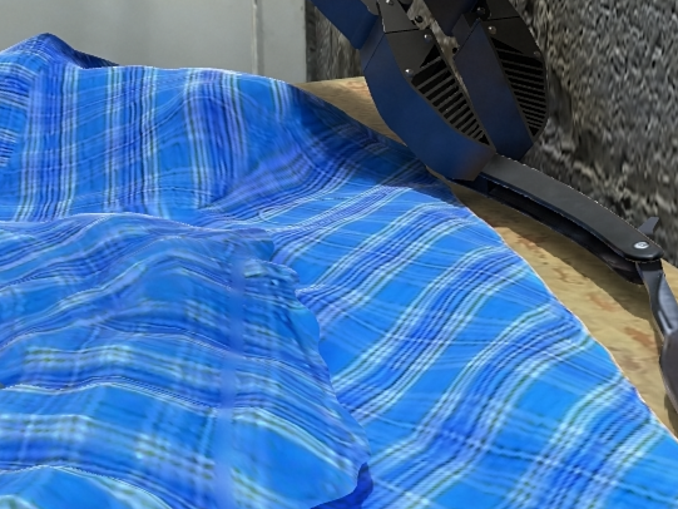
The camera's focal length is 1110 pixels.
Question: For the log: distance between the black handled folding razor at (499, 174) and pixel (451, 157)? A rough figure will do. Reply in plain English.
Answer: The estimated distance from pixel (451, 157) to the black handled folding razor at (499, 174) is 2 cm.

Question: Work out how far pixel (206, 236) is from pixel (589, 131). A rough figure will do. Reply in plain English.
Answer: The real-world distance between pixel (206, 236) and pixel (589, 131) is approximately 19 cm.

Question: Tell me the distance from the camera to pixel (657, 270). A rough figure will do. Reply in plain English.
Answer: Relative to the camera, pixel (657, 270) sits at a depth of 36 cm.

Question: How much distance lies between pixel (374, 309) and pixel (657, 270), point to point? A rough figure will do. Reply in plain English.
Answer: Pixel (657, 270) lies at a distance from pixel (374, 309) of about 9 cm.

Question: How far from the camera would you say the black handled folding razor at (499, 174) is? A rough figure will do. Reply in plain English.
Answer: The distance between the camera and the black handled folding razor at (499, 174) comes out to 45 cm.

